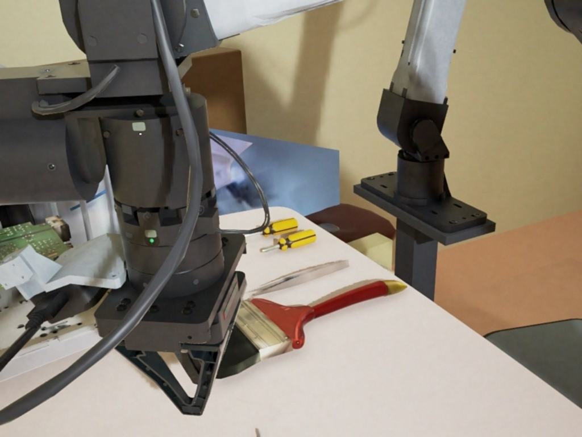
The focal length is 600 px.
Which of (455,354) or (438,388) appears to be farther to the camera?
(455,354)

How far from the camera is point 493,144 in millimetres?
1971

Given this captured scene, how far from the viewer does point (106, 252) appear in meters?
0.371

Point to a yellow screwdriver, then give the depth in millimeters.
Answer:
[299, 242], 727 millimeters

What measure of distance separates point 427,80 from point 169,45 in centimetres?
52.2

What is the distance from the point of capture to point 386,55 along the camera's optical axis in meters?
1.667

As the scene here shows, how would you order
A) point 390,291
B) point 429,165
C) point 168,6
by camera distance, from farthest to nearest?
point 429,165, point 390,291, point 168,6

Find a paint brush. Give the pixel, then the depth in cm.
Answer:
(261,334), 54.2 cm

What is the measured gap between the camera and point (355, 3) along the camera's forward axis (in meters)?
1.568

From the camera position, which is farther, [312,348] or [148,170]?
[312,348]

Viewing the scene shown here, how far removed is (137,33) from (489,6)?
1.733m

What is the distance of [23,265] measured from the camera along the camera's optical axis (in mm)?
347

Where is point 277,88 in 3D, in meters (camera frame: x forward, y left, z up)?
(1.552, 0.036, 0.338)

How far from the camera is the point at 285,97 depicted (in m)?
1.571

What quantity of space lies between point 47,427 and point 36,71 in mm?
291

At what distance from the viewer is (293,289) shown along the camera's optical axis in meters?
0.642

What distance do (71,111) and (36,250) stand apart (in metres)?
0.384

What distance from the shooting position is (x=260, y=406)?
0.478 meters

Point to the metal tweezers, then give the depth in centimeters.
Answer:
(322, 272), 66.4 centimeters

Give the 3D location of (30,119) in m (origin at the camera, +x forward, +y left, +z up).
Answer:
(0.302, 0.132, 0.050)
